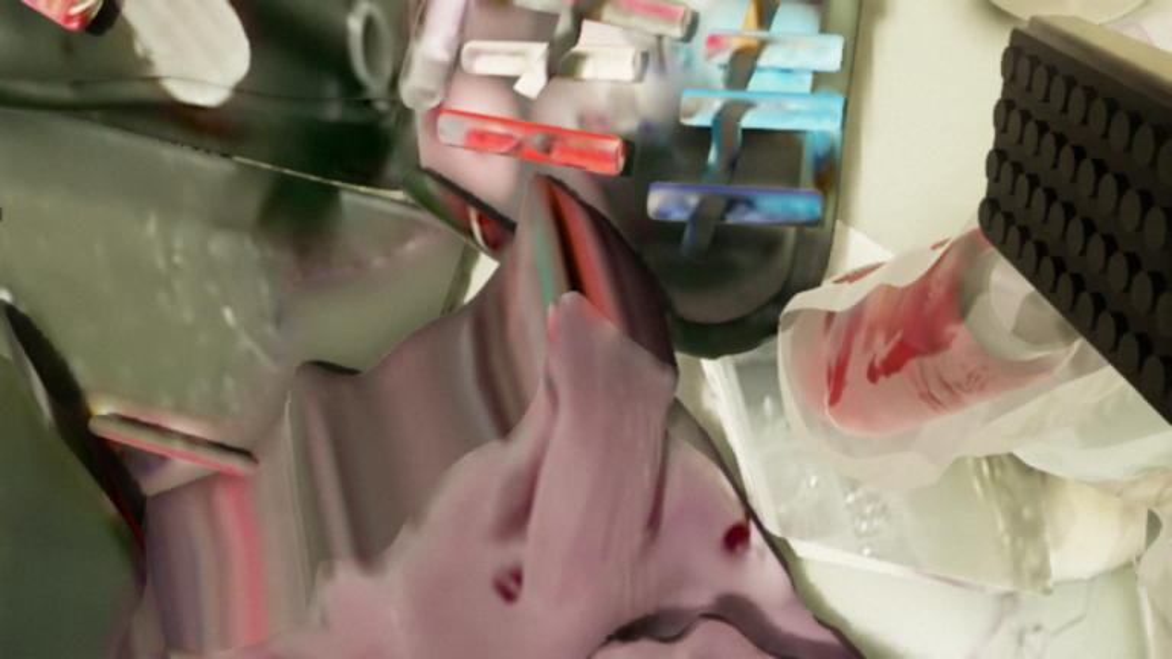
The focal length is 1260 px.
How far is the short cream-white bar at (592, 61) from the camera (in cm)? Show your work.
Actual size ≈ 2.5 cm
Endpoints: (560, 60), (640, 63)
Size in the image = √((640 − 560)² + (63 − 60)²) = 80 px
Depth = focal length × actual size / size in the image = 1260 × 2.5 / 80 = 39.4 cm
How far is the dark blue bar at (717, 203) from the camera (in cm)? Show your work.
Actual size ≈ 5.0 cm
Endpoints: (647, 200), (820, 209)
Size in the image = √((820 − 647)² + (209 − 200)²) = 173 px
Depth = focal length × actual size / size in the image = 1260 × 5.0 / 173 = 36.4 cm
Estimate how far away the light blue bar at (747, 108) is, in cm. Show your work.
Actual size ≈ 4.7 cm
Endpoints: (680, 106), (842, 112)
Size in the image = √((842 − 680)² + (112 − 106)²) = 162 px
Depth = focal length × actual size / size in the image = 1260 × 4.7 / 162 = 36.6 cm
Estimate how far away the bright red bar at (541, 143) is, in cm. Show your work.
Actual size ≈ 6.1 cm
Endpoints: (436, 126), (623, 157)
Size in the image = √((623 − 436)² + (157 − 126)²) = 190 px
Depth = focal length × actual size / size in the image = 1260 × 6.1 / 190 = 40.5 cm
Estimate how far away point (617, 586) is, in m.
0.351
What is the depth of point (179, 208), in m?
0.407
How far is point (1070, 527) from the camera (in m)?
0.413
